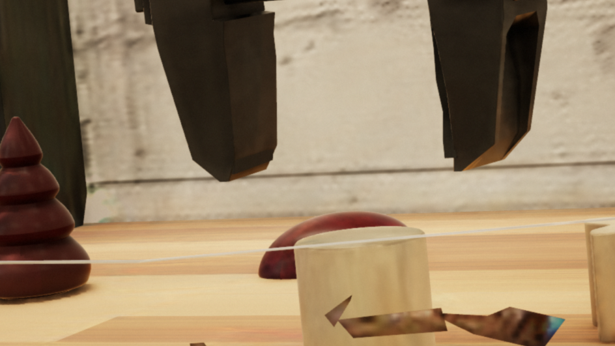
**Identify the one closer to the camera: point (496, 219) or point (187, 68). Answer in a sentence.**
In this photo, of point (496, 219) and point (187, 68), the one closer to the camera is point (187, 68).

**What's the 3D distance point (496, 219) to the dark red cone at pixel (14, 236)? Answer in a sentence.**
The Euclidean distance from point (496, 219) to the dark red cone at pixel (14, 236) measures 16.3 cm.

**the depth at the dark red cone at pixel (14, 236)? Answer in a sentence.**
The dark red cone at pixel (14, 236) has a depth from the camera of 55.8 cm.

**depth of point (448, 106)
Answer in a sentence.**
Point (448, 106) lies at roughly 40.0 cm from the camera.

**Find the distance between point (205, 234) and the camera. Answer in a sentence.**
As far as I can tell, point (205, 234) is 66.2 cm from the camera.

**Point (201, 222) — depth? Answer in a sentence.**
In camera coordinates, point (201, 222) has a depth of 69.3 cm.

**Which is closer to the camera if you compare point (256, 167) and point (354, 213)? Answer in a sentence.**
Depth-wise, of point (256, 167) and point (354, 213), the nearer is point (256, 167).

**I need the actual distance from point (354, 213) to point (201, 222), not the on-screen one. Answer in a sentence.**
distance from point (354, 213) to point (201, 222) is roughly 13.9 cm

